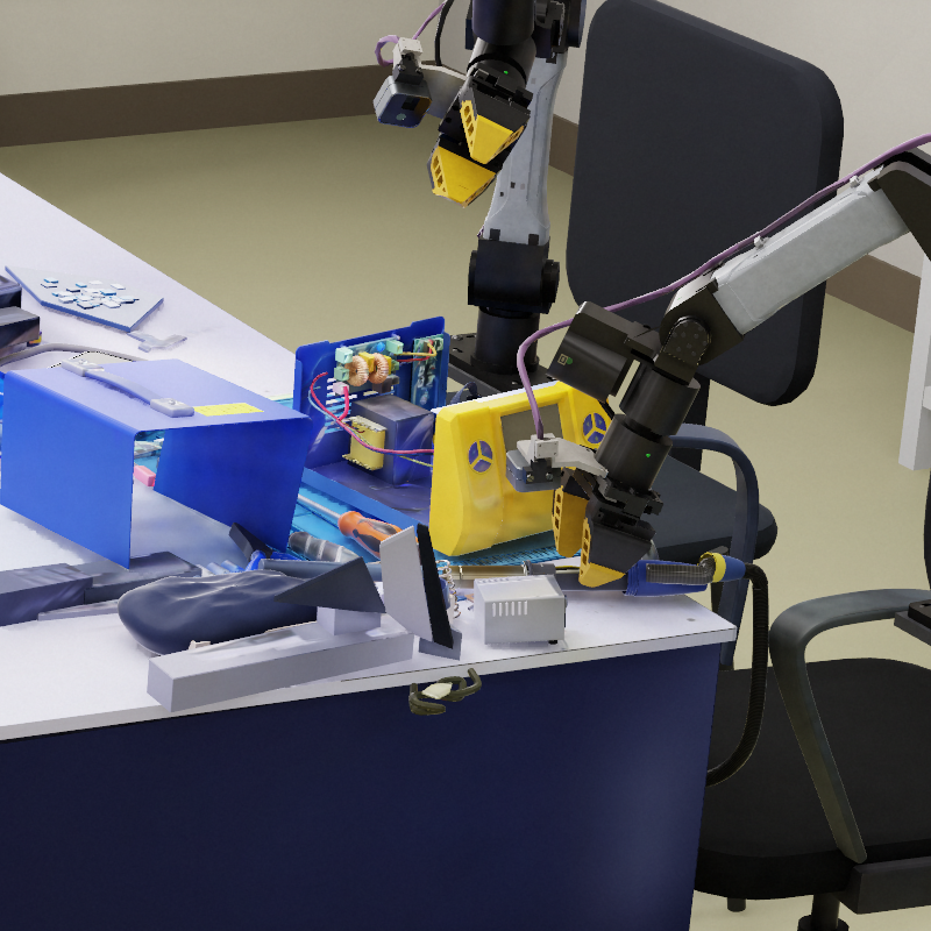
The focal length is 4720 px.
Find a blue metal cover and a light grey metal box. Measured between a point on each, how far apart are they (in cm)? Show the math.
Blue metal cover: at (89, 504), depth ≈ 411.8 cm
Light grey metal box: at (524, 596), depth ≈ 404.6 cm
Difference across the image ≈ 38.9 cm
Depth difference = 411.8 − 404.6 = 7.2 cm
Total distance = √(difference across the image² + depth difference²) = √(38.9² + 7.2²) = 39.6 cm
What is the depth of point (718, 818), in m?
4.455
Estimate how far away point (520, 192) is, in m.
4.674
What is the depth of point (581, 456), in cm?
413.5
